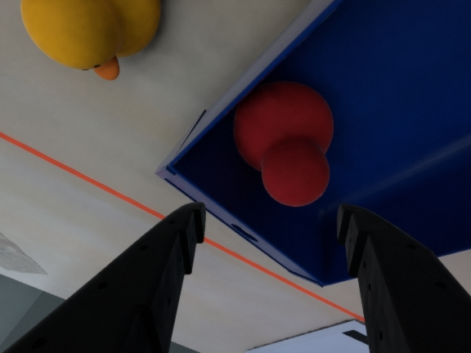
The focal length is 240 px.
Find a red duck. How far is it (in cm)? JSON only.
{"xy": [286, 113], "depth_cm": 9.4}
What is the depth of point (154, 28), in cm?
9.6
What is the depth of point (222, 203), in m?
0.10
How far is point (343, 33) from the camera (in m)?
0.09
